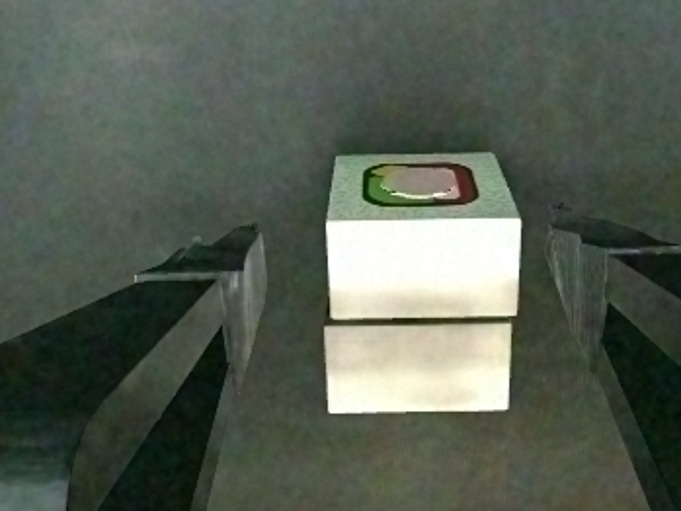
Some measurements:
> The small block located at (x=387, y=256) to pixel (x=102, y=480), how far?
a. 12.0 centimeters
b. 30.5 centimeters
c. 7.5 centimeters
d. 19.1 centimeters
c
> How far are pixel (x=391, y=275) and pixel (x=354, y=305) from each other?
1.0 centimeters
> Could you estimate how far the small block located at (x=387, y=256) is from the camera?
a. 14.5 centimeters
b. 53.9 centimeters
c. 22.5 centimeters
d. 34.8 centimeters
a
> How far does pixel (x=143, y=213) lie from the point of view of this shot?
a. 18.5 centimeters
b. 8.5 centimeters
a
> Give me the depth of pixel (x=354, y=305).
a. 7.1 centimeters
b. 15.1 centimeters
b
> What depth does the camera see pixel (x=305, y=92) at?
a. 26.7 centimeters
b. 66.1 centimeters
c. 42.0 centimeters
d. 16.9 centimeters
d
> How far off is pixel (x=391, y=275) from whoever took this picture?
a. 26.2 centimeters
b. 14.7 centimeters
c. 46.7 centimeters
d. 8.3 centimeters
b
